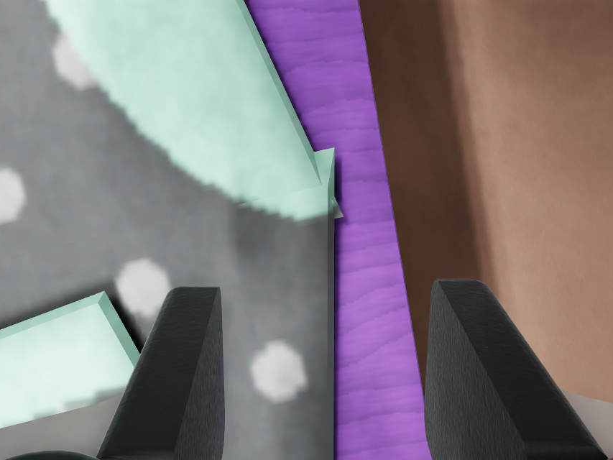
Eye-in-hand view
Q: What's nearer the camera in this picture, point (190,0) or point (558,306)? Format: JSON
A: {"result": "point (190,0)"}
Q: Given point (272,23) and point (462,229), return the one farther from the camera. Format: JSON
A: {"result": "point (462,229)"}
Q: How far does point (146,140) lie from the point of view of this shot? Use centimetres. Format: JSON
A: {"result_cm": 11}
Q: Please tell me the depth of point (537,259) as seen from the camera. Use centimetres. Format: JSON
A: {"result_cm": 22}
